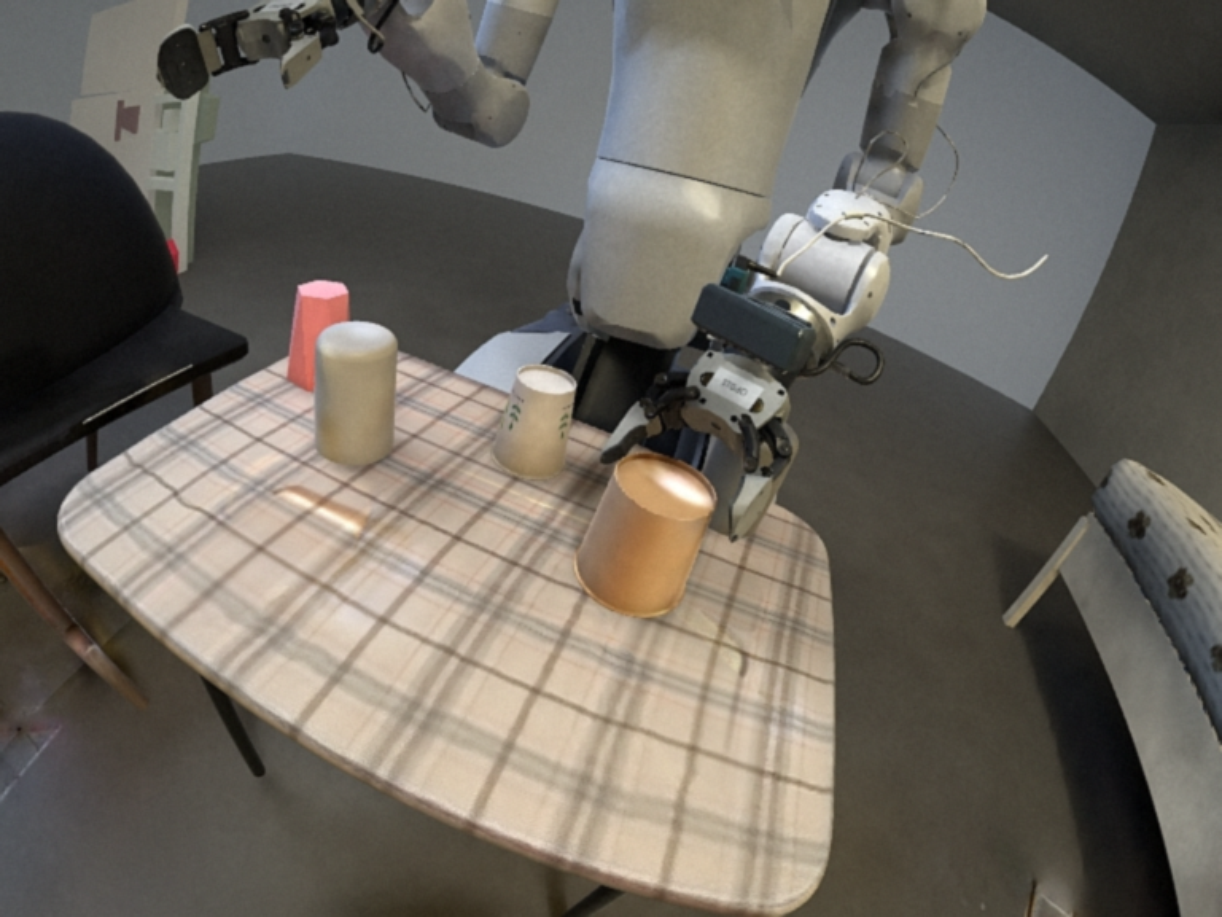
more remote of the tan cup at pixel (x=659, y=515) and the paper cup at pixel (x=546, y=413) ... the paper cup
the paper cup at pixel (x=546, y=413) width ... 2.3 inches
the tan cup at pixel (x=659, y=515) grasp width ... 3.0 inches
